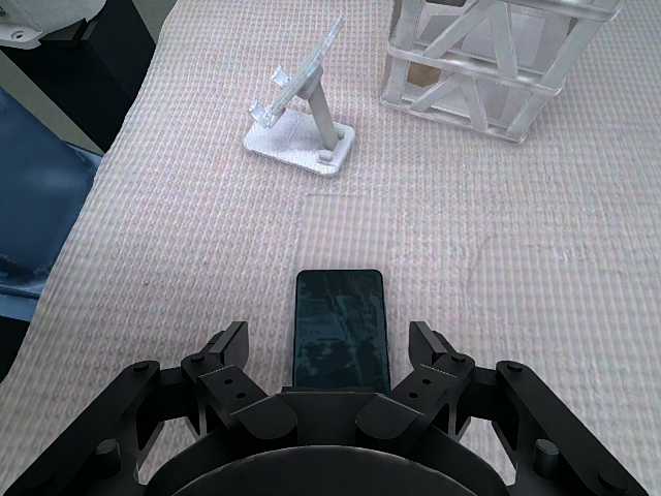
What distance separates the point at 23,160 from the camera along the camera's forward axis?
1.311 ft

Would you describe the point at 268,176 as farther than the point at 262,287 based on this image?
Yes

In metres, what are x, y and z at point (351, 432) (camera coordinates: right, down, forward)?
(0.006, 0.050, 0.085)

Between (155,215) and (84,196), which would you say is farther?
(84,196)

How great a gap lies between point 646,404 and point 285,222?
1.035 feet

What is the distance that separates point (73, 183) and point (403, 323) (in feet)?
1.712

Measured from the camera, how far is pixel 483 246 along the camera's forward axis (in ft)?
0.934

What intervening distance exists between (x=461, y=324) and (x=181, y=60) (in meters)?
0.446

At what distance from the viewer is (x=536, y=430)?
0.088m

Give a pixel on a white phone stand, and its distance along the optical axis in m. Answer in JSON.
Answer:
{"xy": [281, 142], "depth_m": 0.329}

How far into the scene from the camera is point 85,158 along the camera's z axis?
0.507 metres

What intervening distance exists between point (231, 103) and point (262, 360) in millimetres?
287

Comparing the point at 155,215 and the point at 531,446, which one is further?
the point at 155,215

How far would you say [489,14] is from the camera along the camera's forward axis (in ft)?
0.796

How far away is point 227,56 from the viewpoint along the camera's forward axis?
398mm

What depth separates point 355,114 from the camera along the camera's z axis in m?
0.354

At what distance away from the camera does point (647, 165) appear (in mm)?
314

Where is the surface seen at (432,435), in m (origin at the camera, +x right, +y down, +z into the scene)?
(0.027, 0.050, 0.084)
